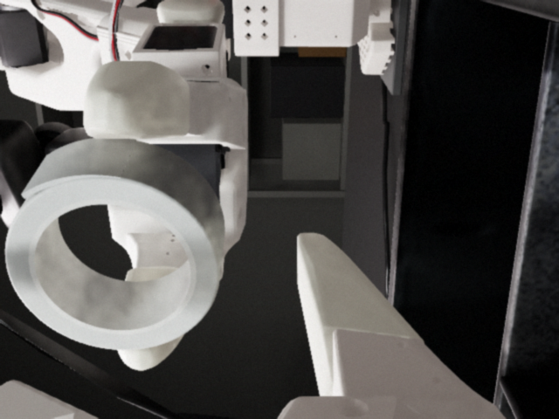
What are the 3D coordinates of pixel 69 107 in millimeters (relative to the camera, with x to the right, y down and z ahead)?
(-112, -54, 358)

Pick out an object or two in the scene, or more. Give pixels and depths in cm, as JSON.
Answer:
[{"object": "white tape roll", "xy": [136, 184], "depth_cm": 13.8}]

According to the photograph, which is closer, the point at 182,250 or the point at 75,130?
the point at 182,250

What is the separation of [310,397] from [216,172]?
143 millimetres

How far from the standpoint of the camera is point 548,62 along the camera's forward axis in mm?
121

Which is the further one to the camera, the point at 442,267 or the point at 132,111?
the point at 442,267

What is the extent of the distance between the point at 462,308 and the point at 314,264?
0.381 ft

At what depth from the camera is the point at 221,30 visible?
0.846ft

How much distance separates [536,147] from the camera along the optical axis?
12.6cm

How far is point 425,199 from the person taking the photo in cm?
21.5

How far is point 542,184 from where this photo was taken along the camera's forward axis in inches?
5.06

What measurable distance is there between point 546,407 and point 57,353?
0.463 ft

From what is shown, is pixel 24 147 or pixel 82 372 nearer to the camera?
pixel 82 372

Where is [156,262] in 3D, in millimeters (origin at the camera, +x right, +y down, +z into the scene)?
(-38, 16, 209)

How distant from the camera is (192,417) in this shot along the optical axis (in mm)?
1438

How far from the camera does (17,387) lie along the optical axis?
8.4cm

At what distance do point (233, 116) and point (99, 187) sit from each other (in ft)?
0.247

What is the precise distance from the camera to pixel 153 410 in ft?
0.717
